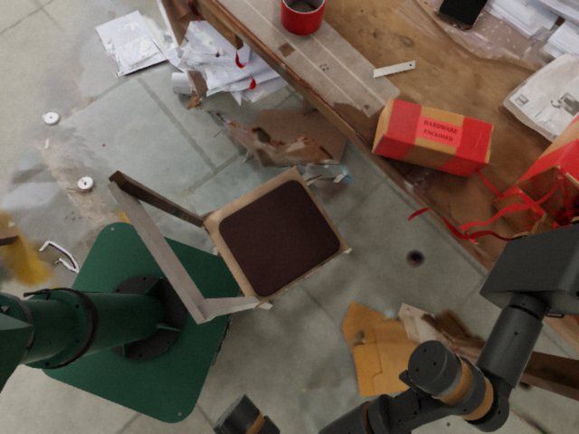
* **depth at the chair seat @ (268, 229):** 0.88m.
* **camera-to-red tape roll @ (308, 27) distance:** 0.67m.
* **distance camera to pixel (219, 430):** 0.48m.
